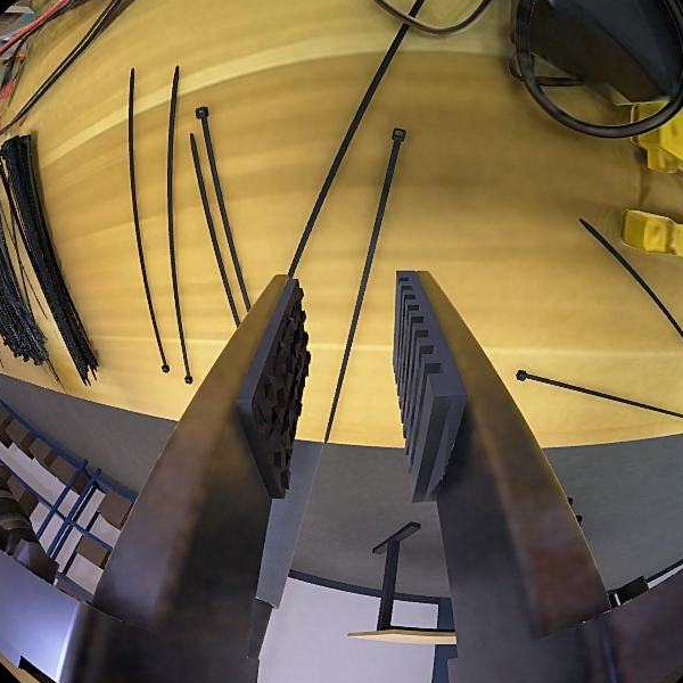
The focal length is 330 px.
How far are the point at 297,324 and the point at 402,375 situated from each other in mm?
23

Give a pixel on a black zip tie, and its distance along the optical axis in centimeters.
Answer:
[354, 122], 11.1 centimeters

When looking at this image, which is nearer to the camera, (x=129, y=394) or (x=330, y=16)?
(x=330, y=16)

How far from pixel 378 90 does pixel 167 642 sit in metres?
0.154

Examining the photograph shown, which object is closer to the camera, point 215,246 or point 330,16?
point 330,16

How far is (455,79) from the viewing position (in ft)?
0.309

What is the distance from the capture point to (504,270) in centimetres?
13.6

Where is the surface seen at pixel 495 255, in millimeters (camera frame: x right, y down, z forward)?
(70, -39, 134)

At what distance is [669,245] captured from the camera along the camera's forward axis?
3.37 inches

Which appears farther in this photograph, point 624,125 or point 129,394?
point 129,394

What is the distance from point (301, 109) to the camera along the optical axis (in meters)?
0.112

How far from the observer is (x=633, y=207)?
101 millimetres

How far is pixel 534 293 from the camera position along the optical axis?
13.9 centimetres

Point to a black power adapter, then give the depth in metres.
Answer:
(569, 41), 0.058 metres

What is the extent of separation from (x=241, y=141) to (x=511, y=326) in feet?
0.518

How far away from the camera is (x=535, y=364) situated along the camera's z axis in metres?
0.162

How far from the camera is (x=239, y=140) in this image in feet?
0.405

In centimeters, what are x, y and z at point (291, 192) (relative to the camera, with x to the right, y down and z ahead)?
(-2.2, -6.6, 13.5)

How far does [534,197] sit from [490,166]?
2.4 cm
